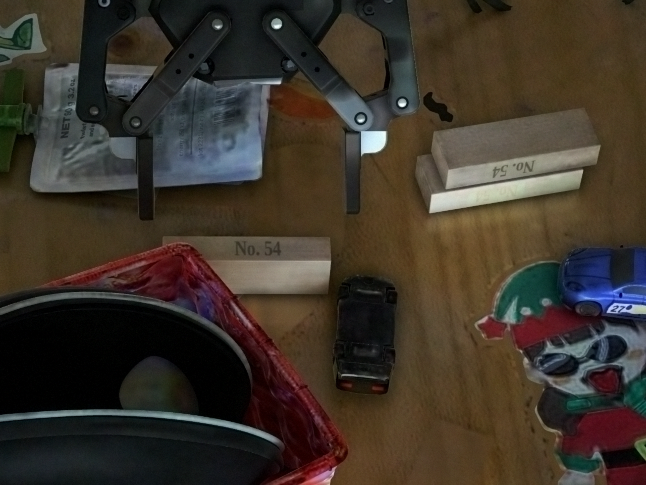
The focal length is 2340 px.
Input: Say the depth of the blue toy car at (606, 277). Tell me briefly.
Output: About 106.6 centimeters from the camera.
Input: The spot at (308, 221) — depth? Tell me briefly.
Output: About 110.2 centimeters from the camera.
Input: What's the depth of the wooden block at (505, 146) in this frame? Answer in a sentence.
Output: It's 109.9 centimeters away.
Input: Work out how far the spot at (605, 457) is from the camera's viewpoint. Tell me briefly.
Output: Maybe 102.7 centimeters.
